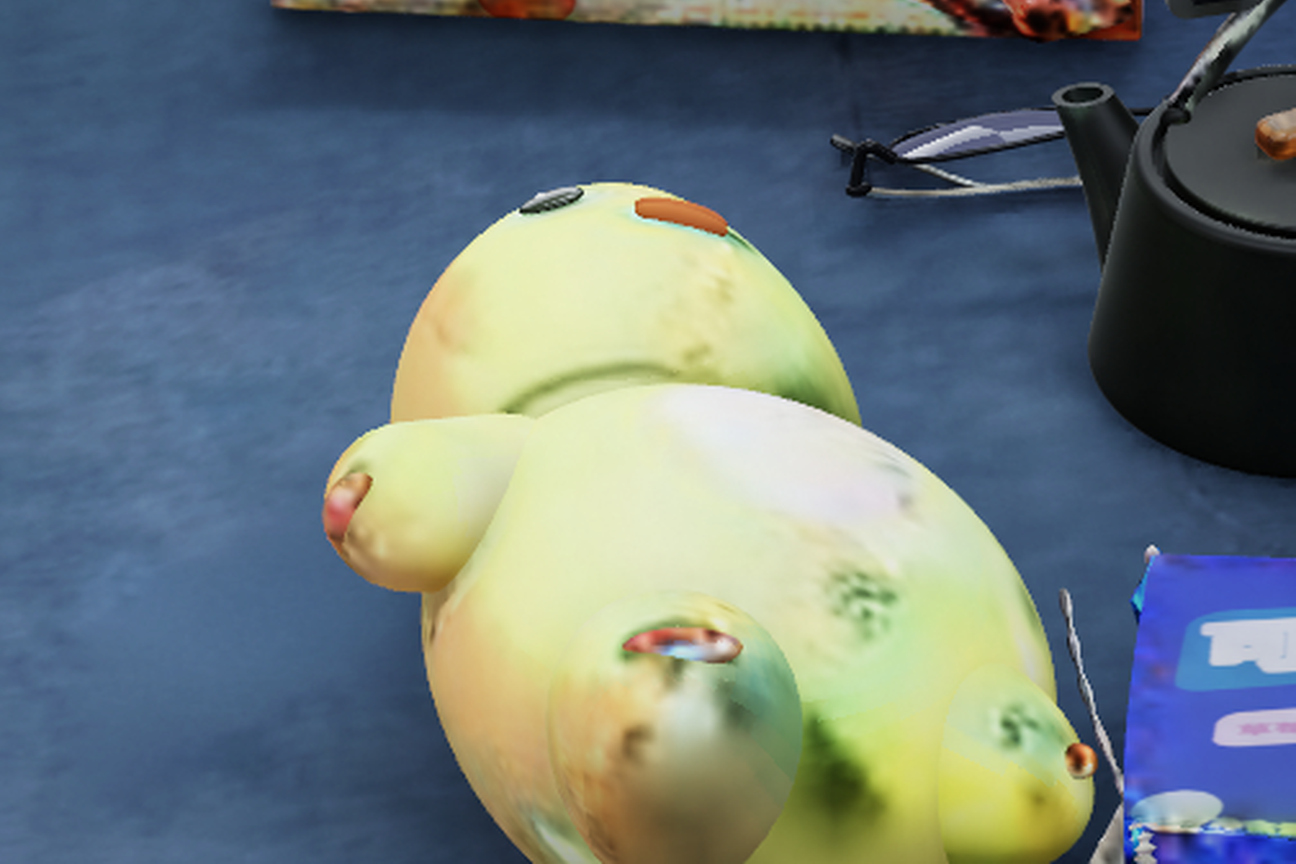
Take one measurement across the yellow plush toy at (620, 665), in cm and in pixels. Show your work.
Real span ≈ 10.5 cm
Edge pixels: (472, 786), (894, 445)
Span in pixels = √((894 − 472)² + (786 − 445)²) = 543 px
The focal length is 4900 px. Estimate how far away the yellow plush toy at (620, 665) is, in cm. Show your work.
Depth = focal length × real span / span in pixels = 4900 × 10.5 / 543 = 94.8 cm
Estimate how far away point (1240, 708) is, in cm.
92.9
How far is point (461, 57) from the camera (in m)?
1.254
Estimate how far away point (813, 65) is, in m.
1.240
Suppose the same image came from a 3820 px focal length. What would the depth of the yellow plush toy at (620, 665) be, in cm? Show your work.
Depth = focal length × real span / span in pixels = 3820 × 10.5 / 543 = 73.9 cm
